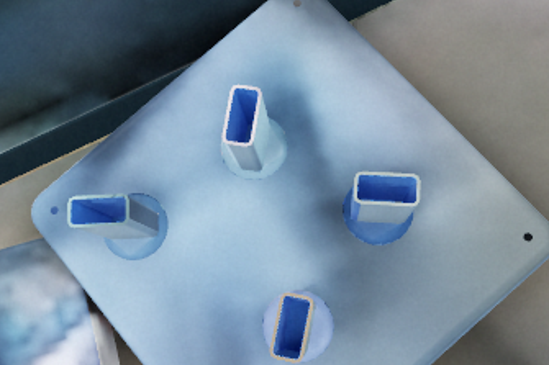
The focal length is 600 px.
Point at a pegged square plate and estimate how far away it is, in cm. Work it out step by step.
Position in the image: (263, 179)
Edges: (142, 363), (430, 103)
Size in the image = √((430 − 142)² + (363 − 103)²) = 388 px
Actual size ≈ 13.3 cm
Distance from the camera = focal length × actual size / size in the image = 600 × 13.3 / 388 = 20.6 cm
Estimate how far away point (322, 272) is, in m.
0.203
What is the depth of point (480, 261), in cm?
19.9
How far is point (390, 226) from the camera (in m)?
0.200
